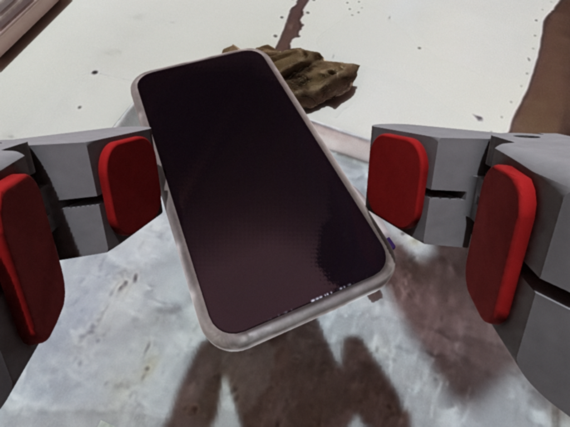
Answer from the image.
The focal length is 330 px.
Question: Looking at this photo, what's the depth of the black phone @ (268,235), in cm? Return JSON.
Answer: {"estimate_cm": 13.0}

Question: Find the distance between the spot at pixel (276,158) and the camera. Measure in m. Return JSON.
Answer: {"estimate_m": 0.149}

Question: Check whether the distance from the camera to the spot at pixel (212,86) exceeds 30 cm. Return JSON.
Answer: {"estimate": false}

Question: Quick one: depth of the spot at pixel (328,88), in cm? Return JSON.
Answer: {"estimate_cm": 36.7}

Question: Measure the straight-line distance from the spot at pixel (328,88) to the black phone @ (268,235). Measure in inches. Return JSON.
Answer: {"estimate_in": 11.2}

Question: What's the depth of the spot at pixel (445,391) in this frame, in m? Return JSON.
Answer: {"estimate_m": 0.262}

